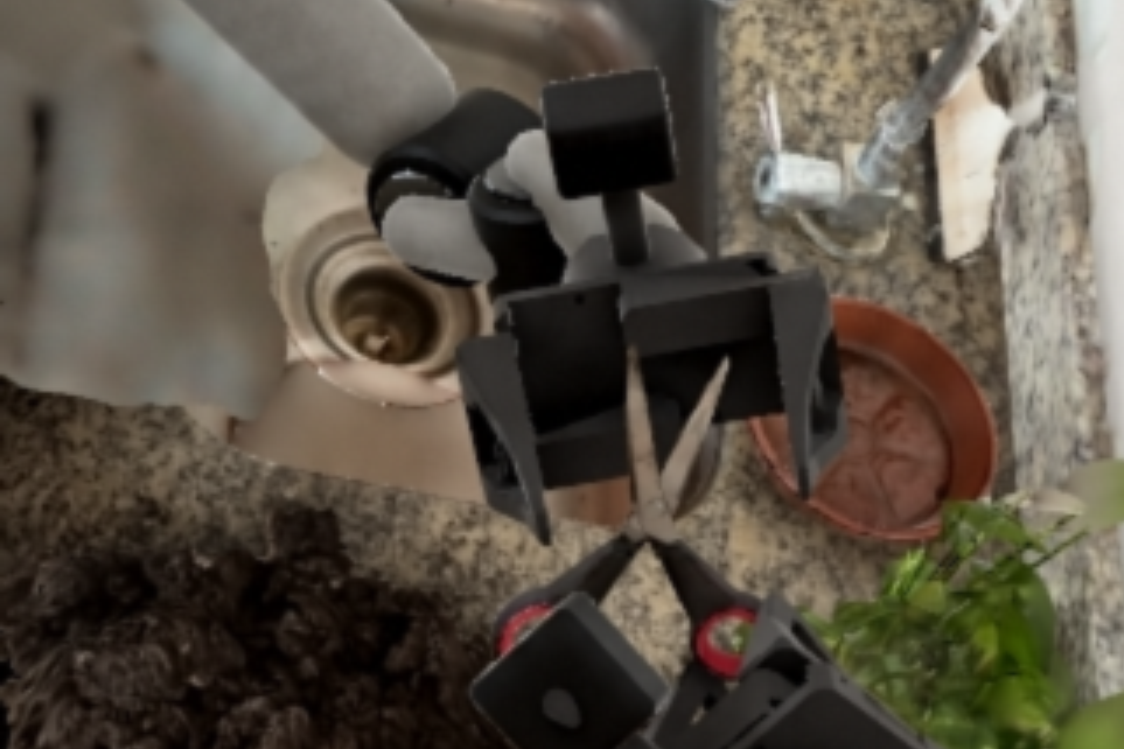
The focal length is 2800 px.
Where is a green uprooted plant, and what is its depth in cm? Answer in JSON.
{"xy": [922, 649], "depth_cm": 117.4}
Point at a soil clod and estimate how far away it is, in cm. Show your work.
Pixel: (145, 638)
Opposite edges: (98, 679), (195, 631)
Apparent size = √((195 − 98)² + (679 − 631)²) = 108 px
True size ≈ 4.4 cm
Depth = focal length × true size ÷ apparent size = 2800 × 4.4 ÷ 108 = 114.1 cm
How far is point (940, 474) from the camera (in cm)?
145.4
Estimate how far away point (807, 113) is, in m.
1.552
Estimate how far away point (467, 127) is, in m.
1.098
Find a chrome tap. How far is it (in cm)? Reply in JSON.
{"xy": [817, 208], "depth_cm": 147.8}
